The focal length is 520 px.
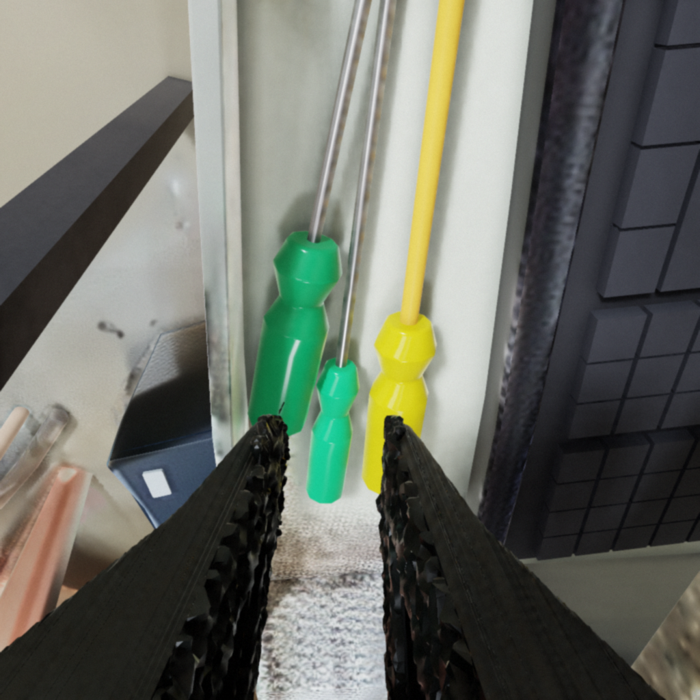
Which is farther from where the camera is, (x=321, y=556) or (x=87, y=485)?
(x=87, y=485)

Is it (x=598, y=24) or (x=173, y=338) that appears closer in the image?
(x=598, y=24)

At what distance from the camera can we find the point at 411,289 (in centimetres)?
17.3

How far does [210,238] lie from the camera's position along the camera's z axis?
124mm

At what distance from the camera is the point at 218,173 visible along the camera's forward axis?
117mm

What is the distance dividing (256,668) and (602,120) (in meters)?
0.15

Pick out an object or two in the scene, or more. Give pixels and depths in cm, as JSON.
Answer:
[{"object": "green screwdriver", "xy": [297, 280], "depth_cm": 15.8}, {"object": "yellow screwdriver", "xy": [411, 346], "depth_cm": 17.9}]

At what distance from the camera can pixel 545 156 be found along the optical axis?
0.477 ft

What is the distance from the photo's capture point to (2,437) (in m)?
0.99

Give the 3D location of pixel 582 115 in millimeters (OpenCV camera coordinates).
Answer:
(62, -63, 140)

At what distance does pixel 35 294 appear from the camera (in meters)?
0.28

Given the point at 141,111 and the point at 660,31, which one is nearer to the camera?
the point at 660,31

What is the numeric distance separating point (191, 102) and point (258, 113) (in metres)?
0.66

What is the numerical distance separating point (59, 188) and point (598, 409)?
1.176ft

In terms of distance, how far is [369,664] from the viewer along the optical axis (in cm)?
24.8

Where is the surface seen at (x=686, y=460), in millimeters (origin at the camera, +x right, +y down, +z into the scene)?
(145, 47, 224)

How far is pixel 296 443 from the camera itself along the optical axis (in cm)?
22.7

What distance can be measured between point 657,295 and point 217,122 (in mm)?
153
